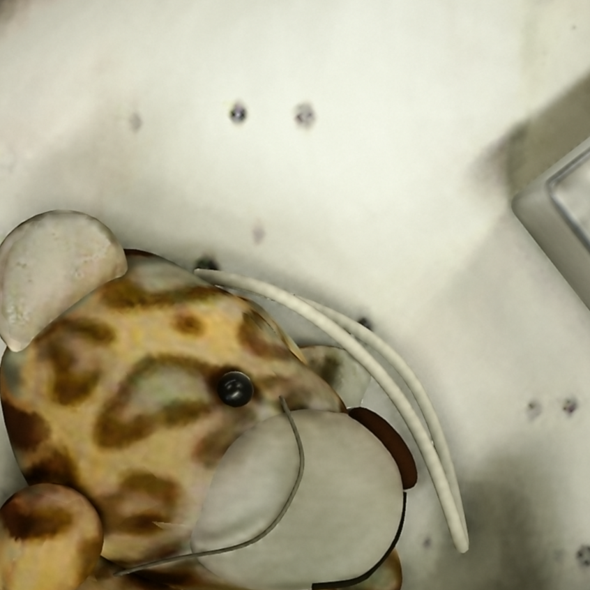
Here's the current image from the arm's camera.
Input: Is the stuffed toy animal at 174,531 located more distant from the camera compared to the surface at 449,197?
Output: No
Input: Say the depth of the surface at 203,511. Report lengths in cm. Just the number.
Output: 9.4
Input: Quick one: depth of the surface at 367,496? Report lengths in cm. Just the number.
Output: 9.0
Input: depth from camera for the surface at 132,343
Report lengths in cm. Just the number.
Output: 9.6
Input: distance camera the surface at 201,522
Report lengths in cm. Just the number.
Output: 9.4
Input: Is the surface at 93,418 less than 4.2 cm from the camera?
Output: No
